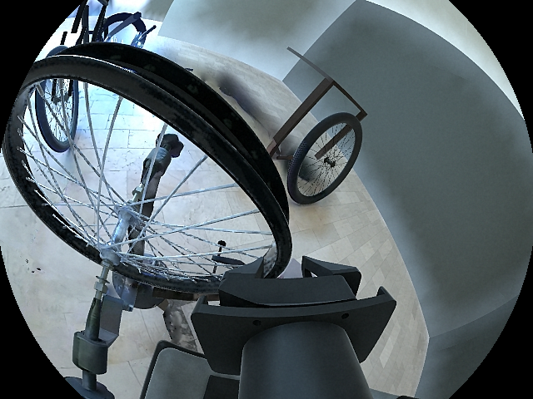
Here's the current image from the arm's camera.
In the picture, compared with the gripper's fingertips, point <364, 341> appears lower.
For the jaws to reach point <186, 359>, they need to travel 8.8 in left, 14.7 in down and 2.9 in forward.
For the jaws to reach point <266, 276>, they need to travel 0.6 in left, 1.7 in down and 1.5 in forward.
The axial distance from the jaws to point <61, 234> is 0.6 in.
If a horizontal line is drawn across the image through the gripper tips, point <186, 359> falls below it.
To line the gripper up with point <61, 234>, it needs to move 15.7 in left.
